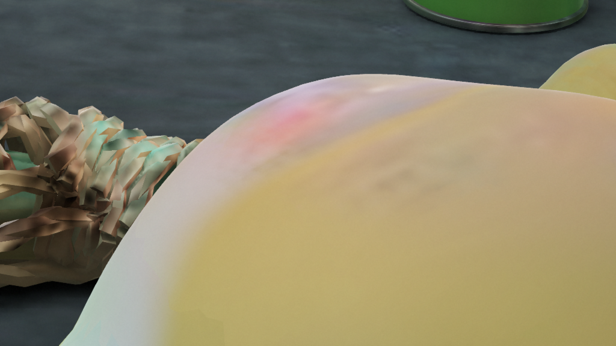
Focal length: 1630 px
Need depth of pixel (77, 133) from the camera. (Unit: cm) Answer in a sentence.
It's about 38.1 cm away.

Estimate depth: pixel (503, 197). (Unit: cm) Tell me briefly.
21.5 cm, roughly.

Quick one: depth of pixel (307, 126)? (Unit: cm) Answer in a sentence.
Its depth is about 23.4 cm.

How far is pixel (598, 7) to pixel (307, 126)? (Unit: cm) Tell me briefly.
Somewhere around 36.7 cm.

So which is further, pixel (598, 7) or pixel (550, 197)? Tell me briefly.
Looks like pixel (598, 7).

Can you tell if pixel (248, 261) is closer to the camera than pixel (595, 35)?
Yes.

